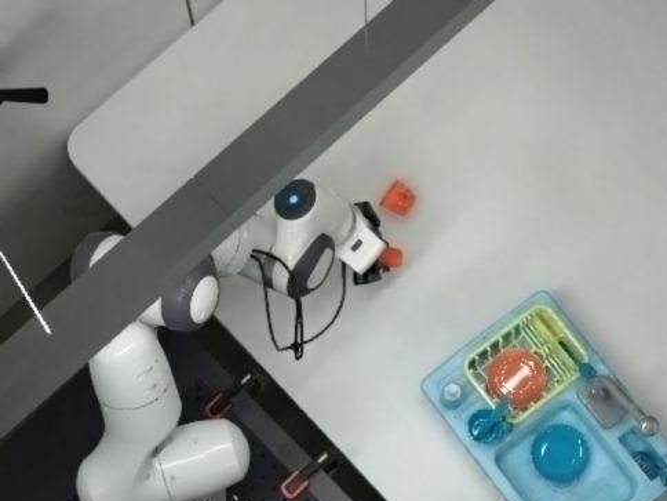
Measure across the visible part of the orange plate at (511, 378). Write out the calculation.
True size ≈ 9.7 cm
Edge pixels: (496, 357), (537, 398)
Size in the image = sqrt((537 - 496)^2 + (398 - 357)^2) = 58 px
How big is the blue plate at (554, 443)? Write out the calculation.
True size ≈ 9.7 cm
Edge pixels: (530, 453), (589, 453)
Size in the image = 589 - 530 = 59 px
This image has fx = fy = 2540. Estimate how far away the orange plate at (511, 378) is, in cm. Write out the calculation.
Depth = focal length * true size / size in the image = 2540 * 9.7 / 58 = 424.8 cm
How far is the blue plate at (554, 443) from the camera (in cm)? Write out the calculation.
Depth = focal length * true size / size in the image = 2540 * 9.7 / 59 = 417.6 cm
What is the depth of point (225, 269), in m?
3.65
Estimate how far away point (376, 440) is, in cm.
424.3
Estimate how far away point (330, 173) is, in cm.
433.8
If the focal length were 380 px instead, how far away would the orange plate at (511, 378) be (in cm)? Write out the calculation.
Depth = focal length * true size / size in the image = 380 * 9.7 / 58 = 63.6 cm
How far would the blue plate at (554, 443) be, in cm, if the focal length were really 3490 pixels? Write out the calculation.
Depth = focal length * true size / size in the image = 3490 * 9.7 / 59 = 573.8 cm
